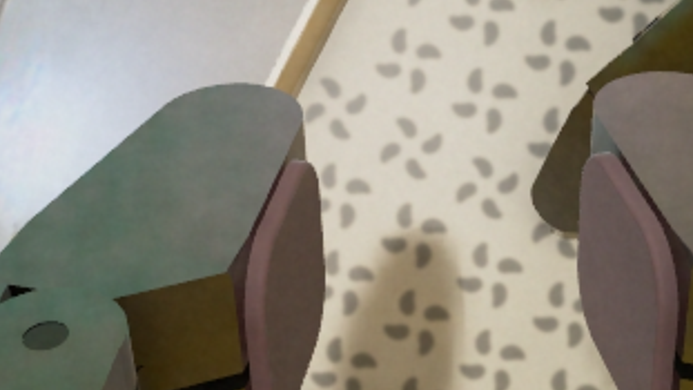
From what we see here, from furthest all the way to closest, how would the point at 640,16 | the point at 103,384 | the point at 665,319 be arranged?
the point at 640,16, the point at 665,319, the point at 103,384

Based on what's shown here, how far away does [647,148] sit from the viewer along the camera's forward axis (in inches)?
7.00

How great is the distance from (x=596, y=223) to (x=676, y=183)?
0.017 meters

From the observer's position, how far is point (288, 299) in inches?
6.97

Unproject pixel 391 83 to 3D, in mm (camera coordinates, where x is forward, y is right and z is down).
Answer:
(446, 15, -36)

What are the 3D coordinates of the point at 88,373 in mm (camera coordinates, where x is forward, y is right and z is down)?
(143, -27, 18)

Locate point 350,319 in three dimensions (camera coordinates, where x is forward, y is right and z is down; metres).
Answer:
(0.450, 0.001, 0.041)

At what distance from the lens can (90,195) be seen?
0.175 meters

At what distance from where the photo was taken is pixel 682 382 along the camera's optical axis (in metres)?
0.166

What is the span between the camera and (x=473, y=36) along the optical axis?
444 mm

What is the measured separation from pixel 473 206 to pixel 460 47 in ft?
0.170

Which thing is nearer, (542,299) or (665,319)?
(665,319)

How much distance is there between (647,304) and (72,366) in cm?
6.9

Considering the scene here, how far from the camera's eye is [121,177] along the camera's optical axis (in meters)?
0.178

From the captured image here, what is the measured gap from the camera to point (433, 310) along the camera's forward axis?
17.66 inches

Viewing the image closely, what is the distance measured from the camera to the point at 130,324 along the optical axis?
0.159 m

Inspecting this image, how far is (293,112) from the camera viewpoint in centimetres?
19.0

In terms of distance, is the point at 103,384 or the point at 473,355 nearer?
the point at 103,384

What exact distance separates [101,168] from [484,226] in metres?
0.278

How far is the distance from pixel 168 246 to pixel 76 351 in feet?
0.072

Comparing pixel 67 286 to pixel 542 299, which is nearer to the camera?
pixel 67 286

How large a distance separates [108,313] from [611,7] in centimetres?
32.0

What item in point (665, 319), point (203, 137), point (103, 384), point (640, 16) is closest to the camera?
point (103, 384)
